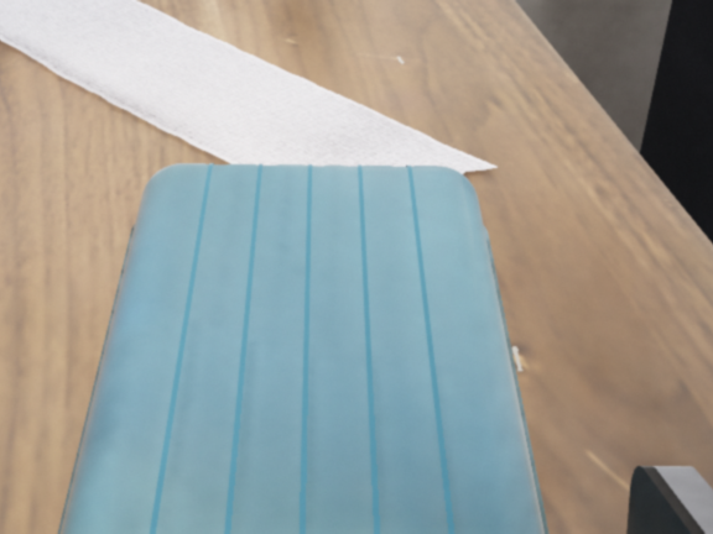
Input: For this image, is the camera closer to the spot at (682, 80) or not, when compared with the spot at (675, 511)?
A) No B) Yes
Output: A
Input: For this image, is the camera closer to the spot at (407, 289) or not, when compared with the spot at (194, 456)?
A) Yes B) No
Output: B
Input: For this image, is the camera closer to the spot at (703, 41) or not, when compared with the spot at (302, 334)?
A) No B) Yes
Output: A
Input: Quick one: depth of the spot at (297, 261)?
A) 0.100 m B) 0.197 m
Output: B
